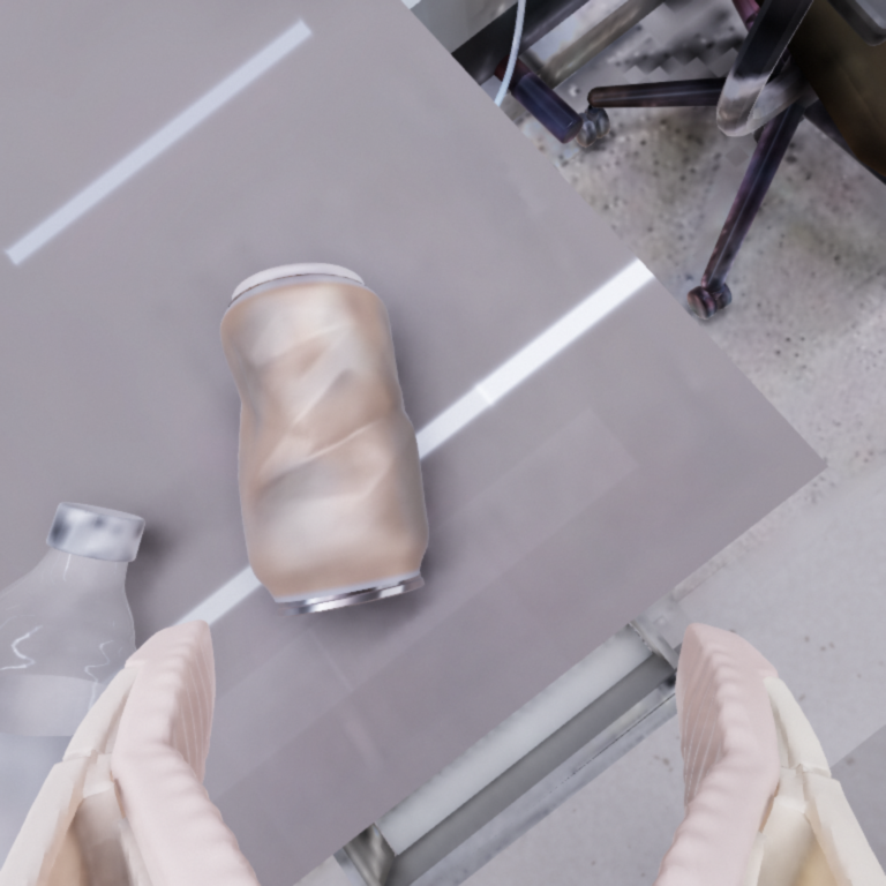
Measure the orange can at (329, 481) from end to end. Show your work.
Physical size ≈ 12.0 cm
Edge pixels: (301, 263), (346, 606)
Size in pixels = sqrt((346 - 301)^2 + (606 - 263)^2) = 346 px
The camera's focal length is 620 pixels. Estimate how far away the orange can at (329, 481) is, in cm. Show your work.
Depth = focal length * physical size / size in pixels = 620 * 12.0 / 346 = 21.5 cm
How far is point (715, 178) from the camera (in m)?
1.165
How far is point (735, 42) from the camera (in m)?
1.197
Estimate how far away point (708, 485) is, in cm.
25.1
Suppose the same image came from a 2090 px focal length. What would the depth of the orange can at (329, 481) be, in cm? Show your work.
Depth = focal length * physical size / size in pixels = 2090 * 12.0 / 346 = 72.5 cm
